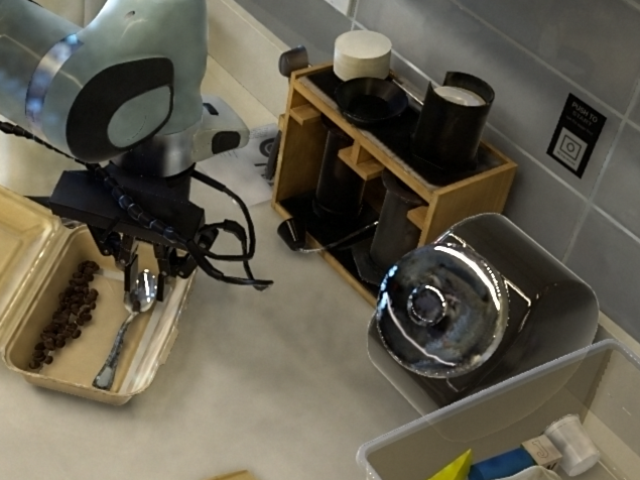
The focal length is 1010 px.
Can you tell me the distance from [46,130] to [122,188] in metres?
0.10

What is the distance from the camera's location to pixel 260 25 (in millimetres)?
1445

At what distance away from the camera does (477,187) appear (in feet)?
3.51

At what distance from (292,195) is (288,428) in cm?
36.6

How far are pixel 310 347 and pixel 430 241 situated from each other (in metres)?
0.18

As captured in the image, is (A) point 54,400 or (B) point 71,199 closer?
(B) point 71,199

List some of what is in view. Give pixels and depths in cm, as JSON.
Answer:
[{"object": "black holder", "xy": [441, 150], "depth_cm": 105.8}, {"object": "white cup", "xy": [561, 432], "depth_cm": 102.7}]

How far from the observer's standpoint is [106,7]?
0.79 meters

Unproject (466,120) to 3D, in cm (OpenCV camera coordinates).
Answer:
(14.6, -12.0, 103.3)

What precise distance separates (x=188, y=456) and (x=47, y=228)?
12.98 inches

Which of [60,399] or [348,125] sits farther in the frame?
[348,125]

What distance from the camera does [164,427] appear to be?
1.00 meters

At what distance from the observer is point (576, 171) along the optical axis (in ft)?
3.47

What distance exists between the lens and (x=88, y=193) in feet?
2.83

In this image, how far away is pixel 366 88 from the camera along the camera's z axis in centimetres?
114.5

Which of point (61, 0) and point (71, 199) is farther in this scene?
point (61, 0)

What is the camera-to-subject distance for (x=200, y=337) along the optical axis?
3.626 feet

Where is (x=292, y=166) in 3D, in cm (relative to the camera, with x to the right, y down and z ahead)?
(-3.4, -9.1, 126.4)
